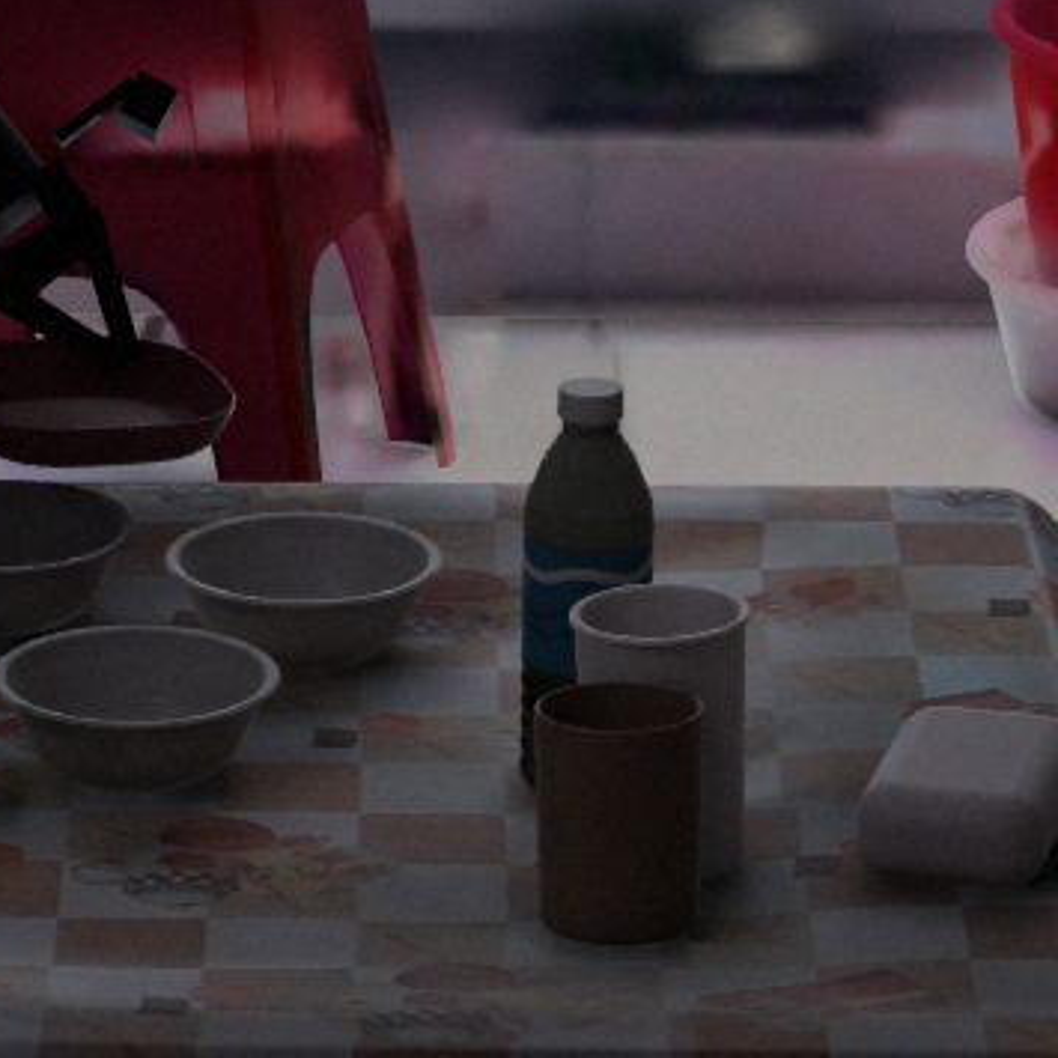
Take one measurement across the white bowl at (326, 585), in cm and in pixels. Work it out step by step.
Real size ~ 11.2 cm
Endpoints: (187, 591), (419, 591)
Apparent size = 419 - 187 = 232 px
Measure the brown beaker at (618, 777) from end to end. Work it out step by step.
Real size ~ 12.2 cm
Endpoints: (618, 682), (618, 944)
Apparent size = 944 - 682 = 262 px
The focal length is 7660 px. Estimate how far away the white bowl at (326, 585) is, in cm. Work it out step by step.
Depth = focal length * real size / apparent size = 7660 * 11.2 / 232 = 369.8 cm
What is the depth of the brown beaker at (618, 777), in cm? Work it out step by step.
Depth = focal length * real size / apparent size = 7660 * 12.2 / 262 = 356.7 cm
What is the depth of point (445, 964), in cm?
336.1
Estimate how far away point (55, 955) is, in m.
3.378
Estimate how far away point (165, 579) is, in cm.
383.8
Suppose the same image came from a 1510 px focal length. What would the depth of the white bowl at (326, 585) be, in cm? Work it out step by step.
Depth = focal length * real size / apparent size = 1510 * 11.2 / 232 = 72.9 cm
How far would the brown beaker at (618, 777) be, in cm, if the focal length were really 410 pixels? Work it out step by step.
Depth = focal length * real size / apparent size = 410 * 12.2 / 262 = 19.1 cm
